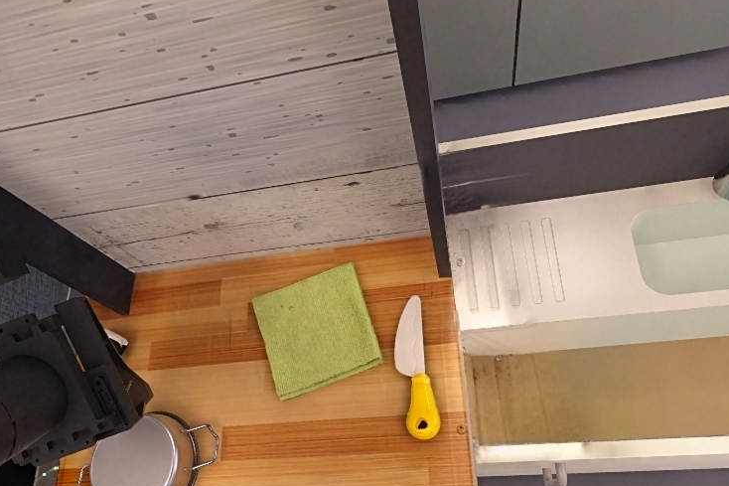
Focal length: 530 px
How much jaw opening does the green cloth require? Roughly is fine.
10 centimeters
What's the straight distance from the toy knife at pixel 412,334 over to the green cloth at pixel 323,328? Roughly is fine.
8 centimeters
